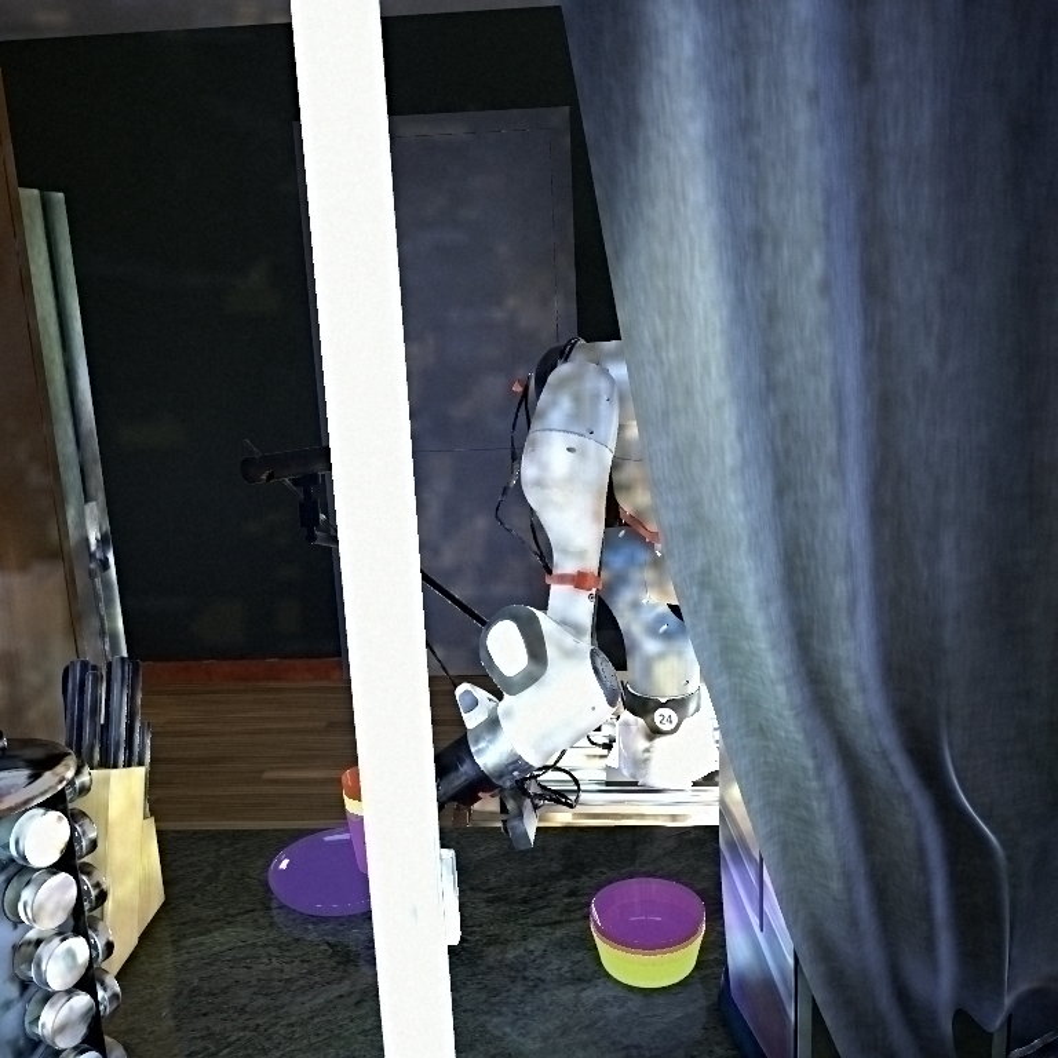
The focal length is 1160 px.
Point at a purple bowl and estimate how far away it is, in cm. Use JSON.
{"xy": [623, 907], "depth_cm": 126.0}
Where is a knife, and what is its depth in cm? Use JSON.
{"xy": [79, 689], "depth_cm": 126.5}
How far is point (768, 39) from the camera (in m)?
0.73
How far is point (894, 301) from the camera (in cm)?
77.6
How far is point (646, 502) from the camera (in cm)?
163.9
